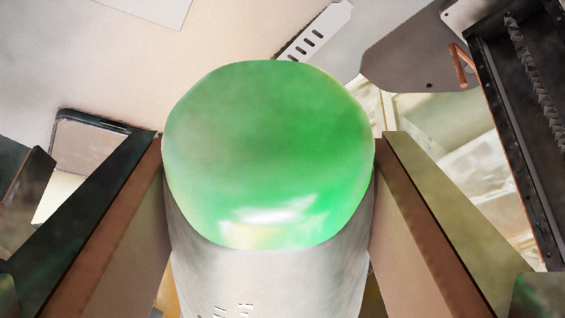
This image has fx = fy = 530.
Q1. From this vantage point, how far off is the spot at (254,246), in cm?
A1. approximately 6.1 cm

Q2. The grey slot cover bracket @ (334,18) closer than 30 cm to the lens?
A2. no

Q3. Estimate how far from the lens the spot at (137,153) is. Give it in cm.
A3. approximately 7.3 cm

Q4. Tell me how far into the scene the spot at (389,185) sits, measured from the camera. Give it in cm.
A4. approximately 6.5 cm

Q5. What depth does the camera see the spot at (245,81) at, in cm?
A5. approximately 6.5 cm

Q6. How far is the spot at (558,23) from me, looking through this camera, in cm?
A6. approximately 73.2 cm

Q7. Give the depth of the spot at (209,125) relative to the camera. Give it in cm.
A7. approximately 6.0 cm

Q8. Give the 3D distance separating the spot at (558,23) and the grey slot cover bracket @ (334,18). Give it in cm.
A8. approximately 51.7 cm

